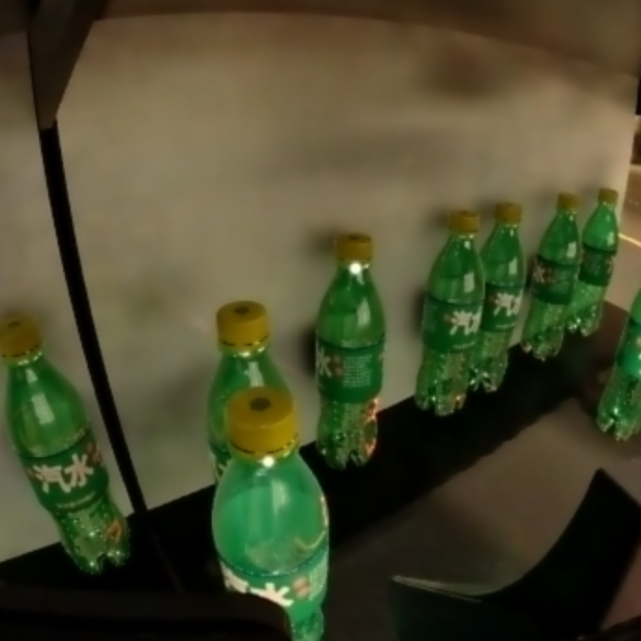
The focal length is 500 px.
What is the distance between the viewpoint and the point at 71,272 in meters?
0.32

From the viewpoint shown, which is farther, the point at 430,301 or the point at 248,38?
the point at 430,301

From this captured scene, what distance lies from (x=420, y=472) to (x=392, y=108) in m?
0.35

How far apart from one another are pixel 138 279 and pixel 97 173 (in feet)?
0.27

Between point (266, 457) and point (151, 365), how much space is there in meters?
0.20

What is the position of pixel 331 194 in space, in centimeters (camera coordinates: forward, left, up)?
(41.0, -1.0, 10.5)

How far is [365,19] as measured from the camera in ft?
1.17

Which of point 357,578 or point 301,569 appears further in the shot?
point 357,578

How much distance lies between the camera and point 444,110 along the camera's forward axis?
444 millimetres

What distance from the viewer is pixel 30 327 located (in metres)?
0.27

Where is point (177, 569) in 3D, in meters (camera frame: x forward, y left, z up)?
(0.373, 0.119, -0.209)

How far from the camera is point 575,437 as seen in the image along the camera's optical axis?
0.52 meters

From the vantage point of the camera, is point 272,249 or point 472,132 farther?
point 472,132

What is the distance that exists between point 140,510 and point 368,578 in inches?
8.83

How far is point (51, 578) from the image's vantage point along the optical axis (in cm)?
34.8

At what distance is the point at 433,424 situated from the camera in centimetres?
54.7

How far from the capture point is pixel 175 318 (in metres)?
0.37
